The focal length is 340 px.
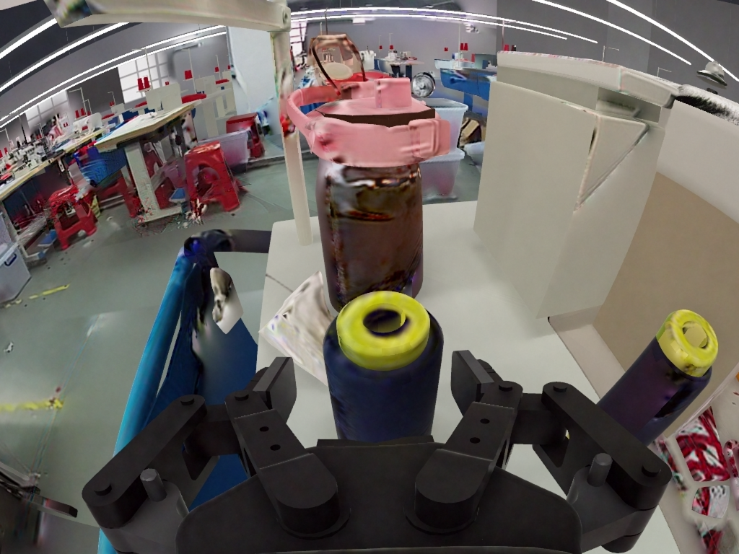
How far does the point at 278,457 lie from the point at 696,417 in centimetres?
30.3

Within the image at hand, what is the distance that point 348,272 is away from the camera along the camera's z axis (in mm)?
237

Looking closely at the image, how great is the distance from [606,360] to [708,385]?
9.6 cm

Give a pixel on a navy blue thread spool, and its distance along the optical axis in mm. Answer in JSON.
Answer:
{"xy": [366, 394], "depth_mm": 118}

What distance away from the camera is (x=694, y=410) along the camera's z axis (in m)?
0.135

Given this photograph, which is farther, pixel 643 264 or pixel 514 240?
pixel 514 240

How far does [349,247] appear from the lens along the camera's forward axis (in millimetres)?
224

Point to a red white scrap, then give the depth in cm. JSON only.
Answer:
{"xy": [693, 444], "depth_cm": 14.0}

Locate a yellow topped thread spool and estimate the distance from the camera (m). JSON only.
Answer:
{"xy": [678, 340], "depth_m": 0.098}

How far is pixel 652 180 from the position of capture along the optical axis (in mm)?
164

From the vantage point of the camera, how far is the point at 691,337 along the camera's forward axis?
4.20 inches

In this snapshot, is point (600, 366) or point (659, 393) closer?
point (659, 393)

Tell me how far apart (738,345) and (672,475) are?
0.099 metres

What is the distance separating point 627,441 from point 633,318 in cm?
19.2

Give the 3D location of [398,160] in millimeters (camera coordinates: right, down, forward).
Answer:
(17, -70, 193)

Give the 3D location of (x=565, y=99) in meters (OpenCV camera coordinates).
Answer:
(0.125, -0.113, 0.170)

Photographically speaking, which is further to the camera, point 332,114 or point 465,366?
point 332,114

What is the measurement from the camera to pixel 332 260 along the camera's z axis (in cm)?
24.1

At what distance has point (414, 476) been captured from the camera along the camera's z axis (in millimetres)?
66

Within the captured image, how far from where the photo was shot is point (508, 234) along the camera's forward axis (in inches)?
10.18
